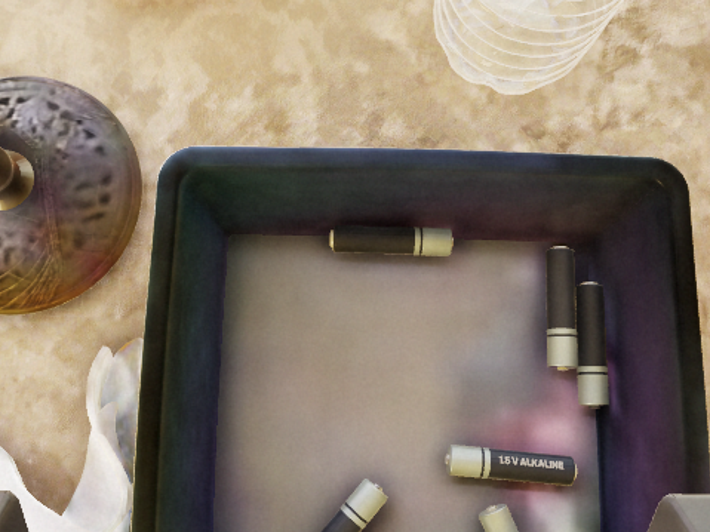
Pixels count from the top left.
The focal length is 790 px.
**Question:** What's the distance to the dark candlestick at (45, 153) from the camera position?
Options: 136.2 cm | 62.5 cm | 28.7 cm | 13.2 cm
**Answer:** 28.7 cm

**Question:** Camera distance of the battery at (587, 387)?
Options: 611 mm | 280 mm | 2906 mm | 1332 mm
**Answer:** 280 mm

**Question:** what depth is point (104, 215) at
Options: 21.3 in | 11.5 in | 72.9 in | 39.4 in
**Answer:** 11.5 in

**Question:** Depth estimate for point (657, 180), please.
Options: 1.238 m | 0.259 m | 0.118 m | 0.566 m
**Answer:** 0.259 m

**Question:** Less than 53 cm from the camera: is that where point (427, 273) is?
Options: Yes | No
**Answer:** Yes

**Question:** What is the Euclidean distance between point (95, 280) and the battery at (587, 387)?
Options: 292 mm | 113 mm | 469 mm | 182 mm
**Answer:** 182 mm

